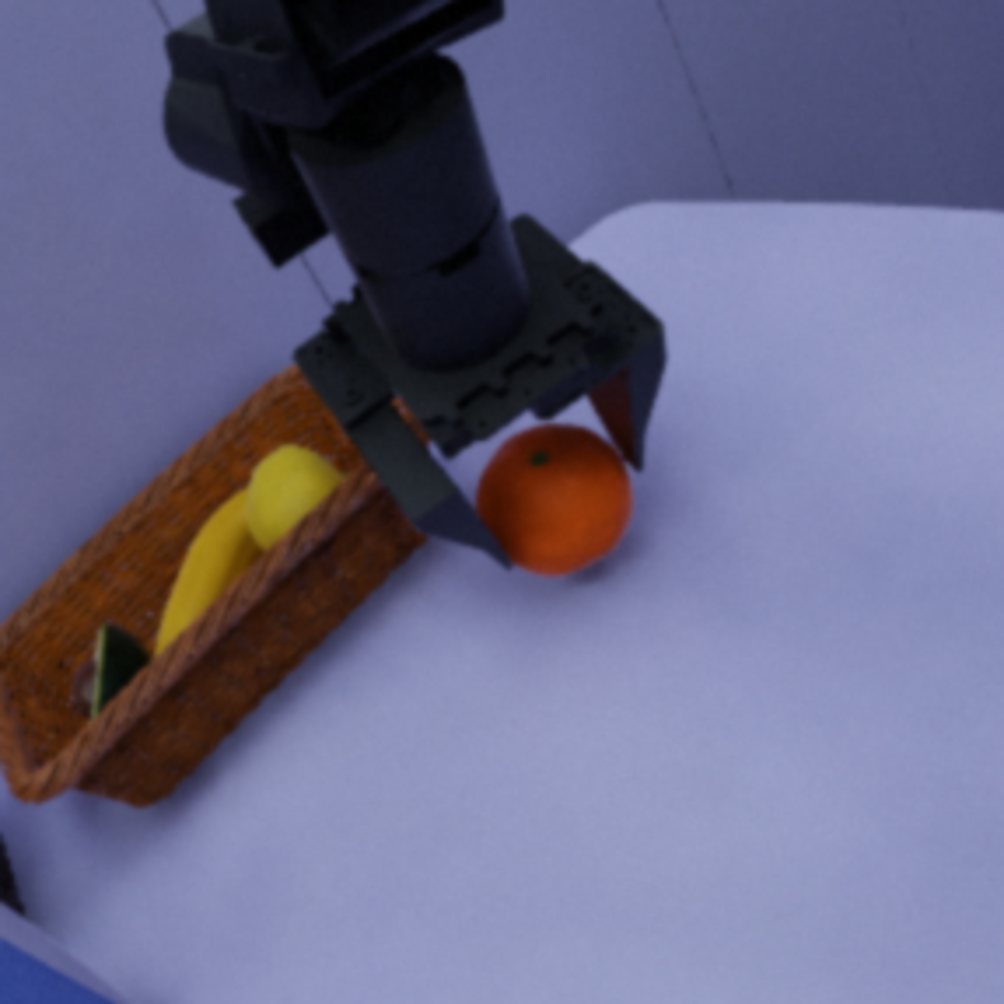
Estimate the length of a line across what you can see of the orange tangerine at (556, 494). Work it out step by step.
Actual size ~ 6.8 cm
Edge pixels: (514, 434), (601, 559)
Size in pixels = sqrt((601 - 514)**2 + (559 - 434)**2) = 152 px
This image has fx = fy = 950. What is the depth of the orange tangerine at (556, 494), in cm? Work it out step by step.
Depth = focal length * actual size / size in pixels = 950 * 6.8 / 152 = 42.5 cm
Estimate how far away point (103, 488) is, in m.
0.539
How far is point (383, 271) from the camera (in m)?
0.287
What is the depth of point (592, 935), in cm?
29.7
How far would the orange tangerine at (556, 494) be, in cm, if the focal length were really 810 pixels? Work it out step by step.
Depth = focal length * actual size / size in pixels = 810 * 6.8 / 152 = 36.2 cm
